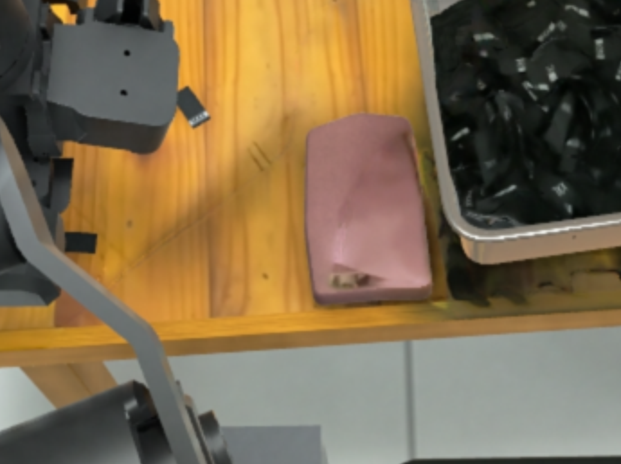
**Can the hand, opened 3 cm, get around the pink block at (355, 177)?**
Nope.

**Depth to the pink block at (355, 177), please. Use cm.**
72.6 cm.

**Need the pink block at (355, 177)'s length. Use cm.**
10.9 cm.

